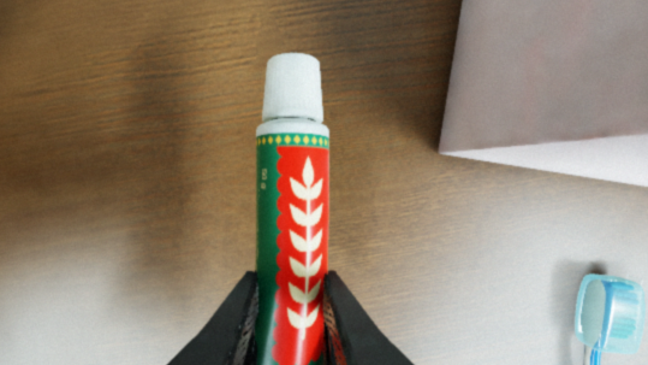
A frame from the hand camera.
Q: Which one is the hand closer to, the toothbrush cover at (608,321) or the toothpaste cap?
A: the toothpaste cap
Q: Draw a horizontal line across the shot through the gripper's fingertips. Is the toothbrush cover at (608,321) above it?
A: no
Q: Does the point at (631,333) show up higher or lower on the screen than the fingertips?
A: lower
